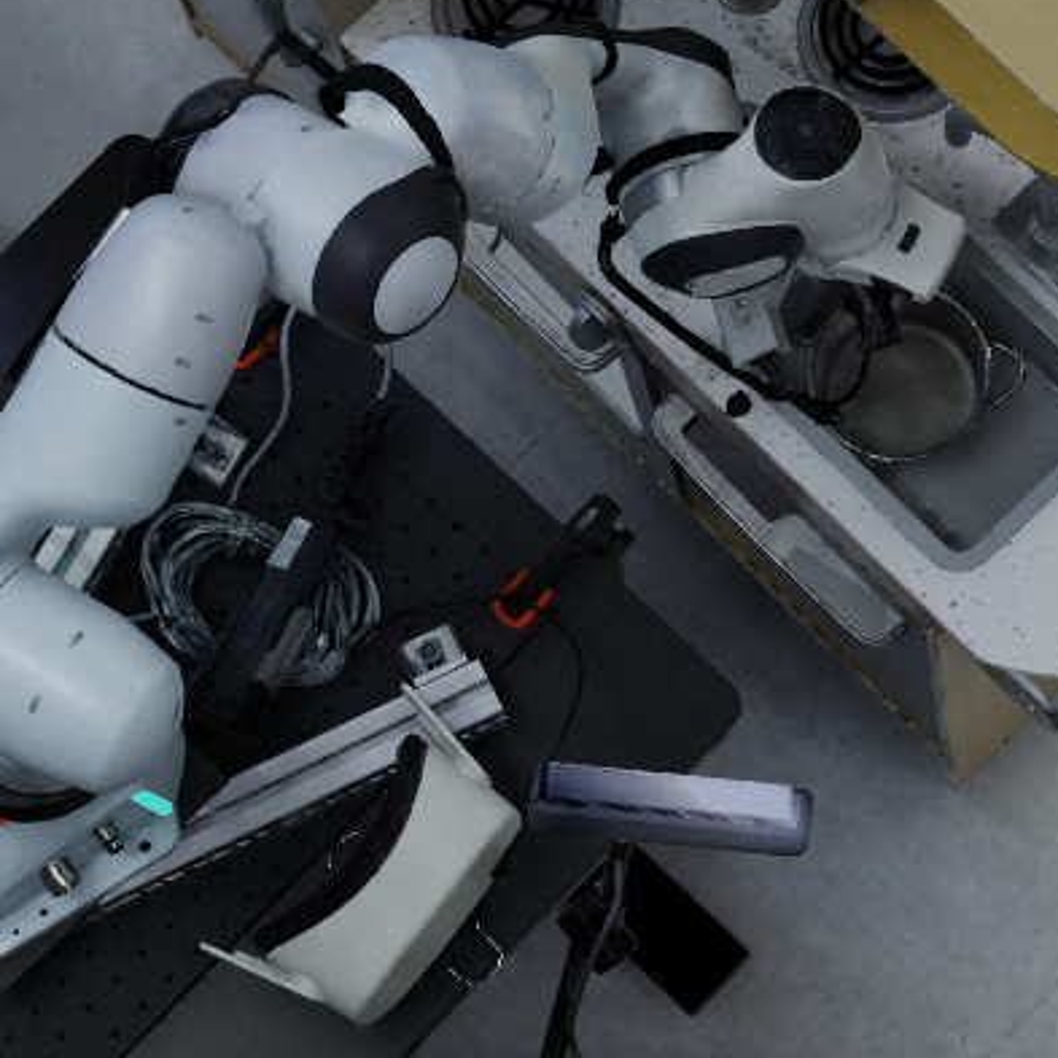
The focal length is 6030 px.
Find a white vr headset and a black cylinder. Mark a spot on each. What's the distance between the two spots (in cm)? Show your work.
White vr headset: pixel (429, 887), depth ≈ 387.7 cm
Black cylinder: pixel (238, 671), depth ≈ 400.8 cm
Offset across the image ≈ 19.4 cm
Depth offset = 400.8 - 387.7 = 13.1 cm
Distance = sqrt(offset across the image^2 + depth offset^2) = sqrt(19.4^2 + 13.1^2) = 23.4 cm
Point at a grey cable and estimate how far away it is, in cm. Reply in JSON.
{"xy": [240, 523], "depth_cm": 407.5}
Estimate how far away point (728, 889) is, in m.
4.750
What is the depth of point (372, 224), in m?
3.637
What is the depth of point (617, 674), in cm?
407.2
